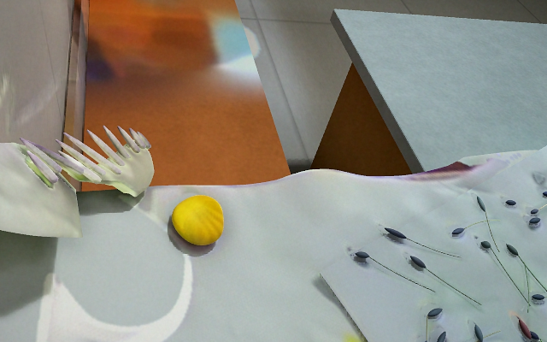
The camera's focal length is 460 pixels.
How broad is the yellow blob?
I'd put it at 2.5cm.
Estimate how far from the lens the yellow blob is.
Close to 22.4cm.
